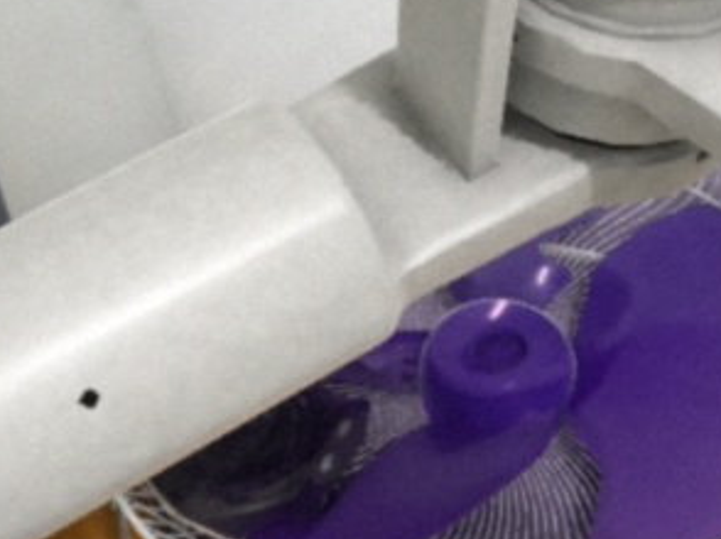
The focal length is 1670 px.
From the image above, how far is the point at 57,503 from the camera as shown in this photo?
1.312ft

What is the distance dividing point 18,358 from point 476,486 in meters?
0.57

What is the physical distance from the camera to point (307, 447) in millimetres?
952

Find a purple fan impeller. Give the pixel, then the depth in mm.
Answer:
(680,346), 991 mm

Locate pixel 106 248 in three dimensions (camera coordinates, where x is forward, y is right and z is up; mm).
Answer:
(399, -60, 5)

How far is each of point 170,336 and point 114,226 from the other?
3.0 centimetres

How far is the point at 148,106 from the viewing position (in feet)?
3.39

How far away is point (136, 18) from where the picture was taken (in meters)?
0.97

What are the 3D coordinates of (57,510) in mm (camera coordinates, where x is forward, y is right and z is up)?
(402, -72, -57)

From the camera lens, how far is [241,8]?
1010 millimetres

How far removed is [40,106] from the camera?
98.9 cm

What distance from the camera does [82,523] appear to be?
39.79 inches

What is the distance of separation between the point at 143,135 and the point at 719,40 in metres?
0.69

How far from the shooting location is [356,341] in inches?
16.78
